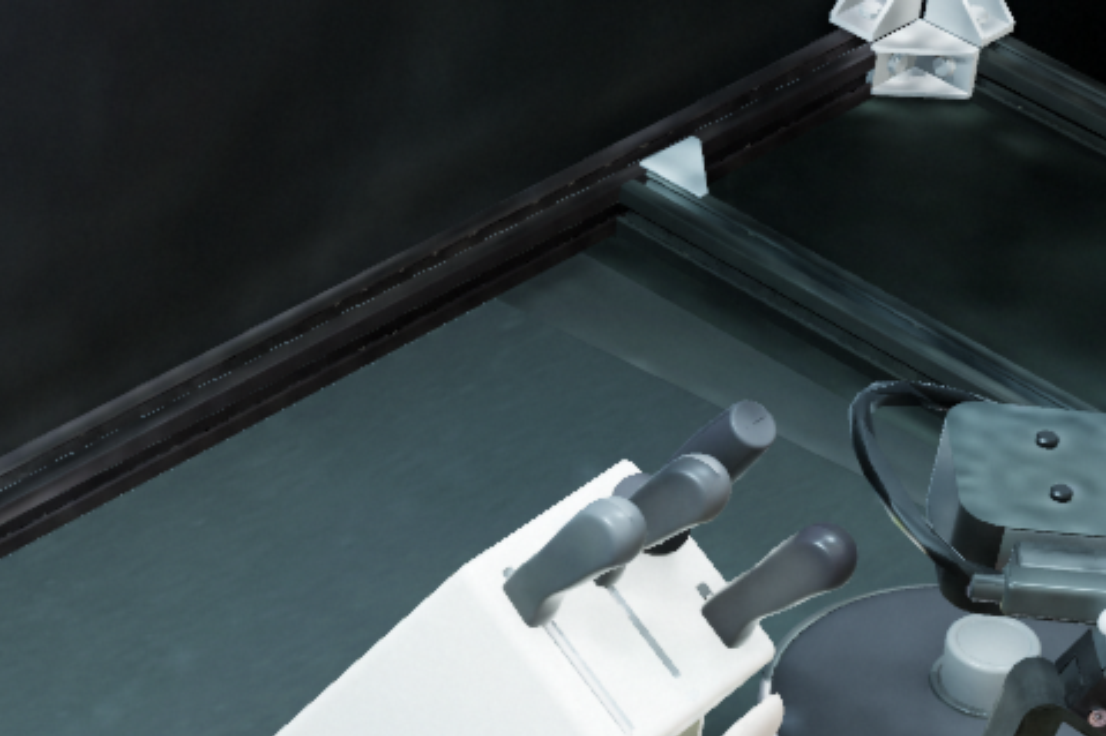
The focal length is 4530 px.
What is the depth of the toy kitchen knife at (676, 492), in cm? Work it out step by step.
Real size ≈ 1.7 cm
Opposite edges: (665, 467), (692, 527)
Size in the image = √((692 - 665)² + (527 - 467)²) = 66 px
Depth = focal length × real size / size in the image = 4530 × 1.7 / 66 = 116.7 cm
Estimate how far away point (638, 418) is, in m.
1.454
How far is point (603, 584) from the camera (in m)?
1.170
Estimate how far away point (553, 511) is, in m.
1.176
